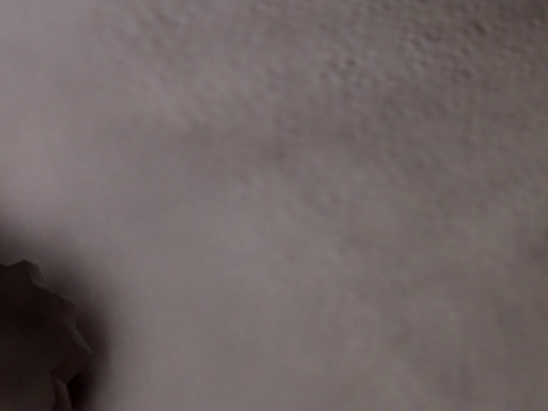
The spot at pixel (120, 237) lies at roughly 9.2 cm from the camera.
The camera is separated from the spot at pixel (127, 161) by 9.6 cm.
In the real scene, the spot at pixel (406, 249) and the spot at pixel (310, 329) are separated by 1.4 cm, point to point.
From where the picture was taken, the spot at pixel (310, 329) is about 8.7 cm away.
